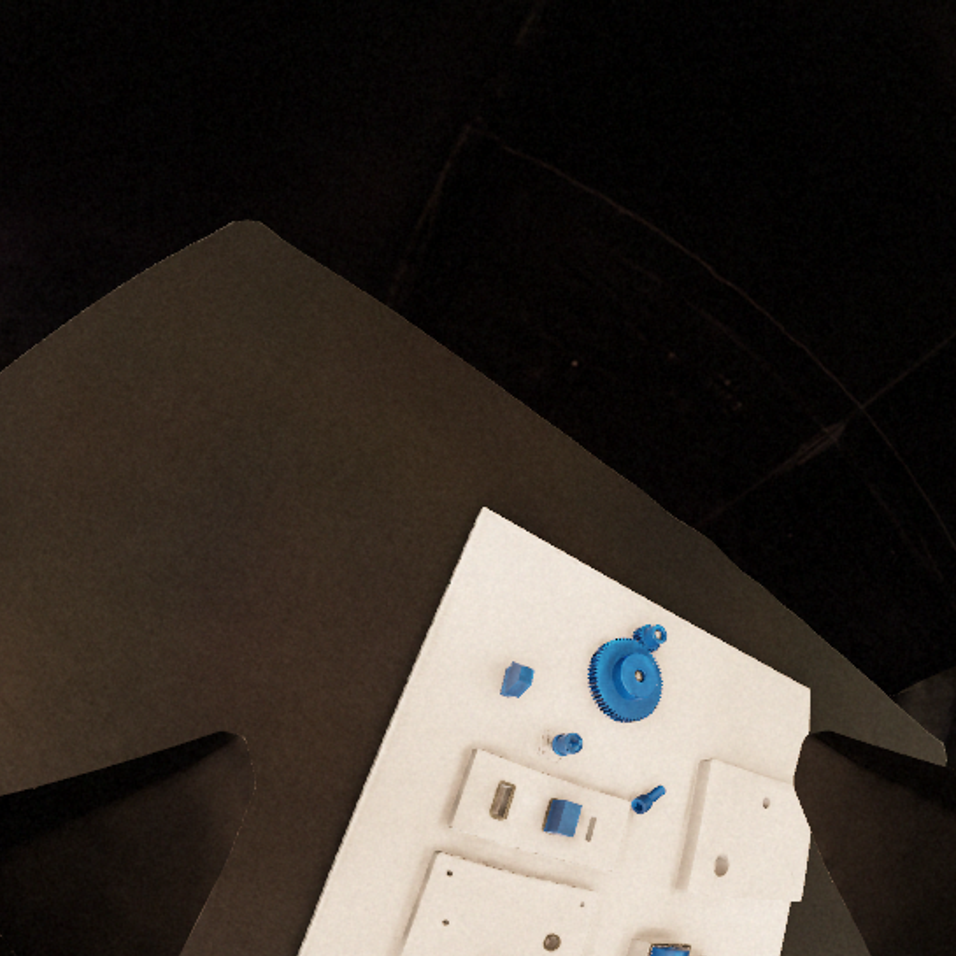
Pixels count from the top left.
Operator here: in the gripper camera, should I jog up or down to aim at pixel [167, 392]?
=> up
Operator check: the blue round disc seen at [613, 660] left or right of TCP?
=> right
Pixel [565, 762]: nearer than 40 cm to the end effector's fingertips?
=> yes
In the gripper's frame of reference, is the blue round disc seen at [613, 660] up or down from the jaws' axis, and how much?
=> down: 9.5 cm
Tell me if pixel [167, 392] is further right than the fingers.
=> no
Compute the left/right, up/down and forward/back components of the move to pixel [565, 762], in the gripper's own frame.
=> right: 2.7 cm, down: 14.7 cm, forward: 22.0 cm
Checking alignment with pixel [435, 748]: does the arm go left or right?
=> left
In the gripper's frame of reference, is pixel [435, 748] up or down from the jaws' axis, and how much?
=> down: 11.9 cm
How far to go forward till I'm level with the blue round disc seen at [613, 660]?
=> 26.9 cm
